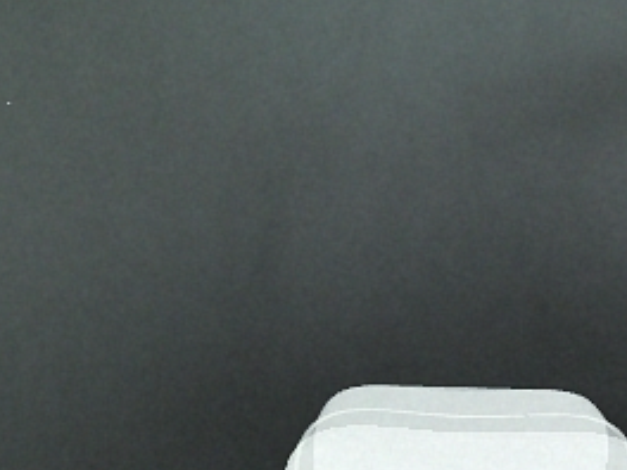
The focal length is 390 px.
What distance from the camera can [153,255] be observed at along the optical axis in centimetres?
18.5

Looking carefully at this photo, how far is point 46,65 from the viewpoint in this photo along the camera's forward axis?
0.19 meters

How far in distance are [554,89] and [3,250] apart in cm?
22.5

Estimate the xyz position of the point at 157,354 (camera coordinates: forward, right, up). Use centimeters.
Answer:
(18.8, -6.1, -5.4)

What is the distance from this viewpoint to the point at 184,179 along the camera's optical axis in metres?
0.18

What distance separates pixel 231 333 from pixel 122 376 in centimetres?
5.4

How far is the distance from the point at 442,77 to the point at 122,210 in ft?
0.44

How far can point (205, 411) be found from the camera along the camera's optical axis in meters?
0.18

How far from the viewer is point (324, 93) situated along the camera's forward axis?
6.26 inches

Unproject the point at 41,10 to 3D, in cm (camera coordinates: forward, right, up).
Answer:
(19.0, -8.6, 7.4)

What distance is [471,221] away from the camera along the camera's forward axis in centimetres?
14.3

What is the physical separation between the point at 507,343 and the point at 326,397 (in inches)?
3.21

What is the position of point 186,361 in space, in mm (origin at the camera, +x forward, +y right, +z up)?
(184, -49, -57)

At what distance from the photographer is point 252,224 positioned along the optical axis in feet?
0.56

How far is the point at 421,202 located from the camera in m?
0.15

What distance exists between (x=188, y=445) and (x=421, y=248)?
13.8 centimetres

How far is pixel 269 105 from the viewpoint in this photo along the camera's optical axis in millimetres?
166

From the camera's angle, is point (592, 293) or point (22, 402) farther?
point (22, 402)

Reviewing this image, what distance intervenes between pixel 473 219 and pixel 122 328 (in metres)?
0.15
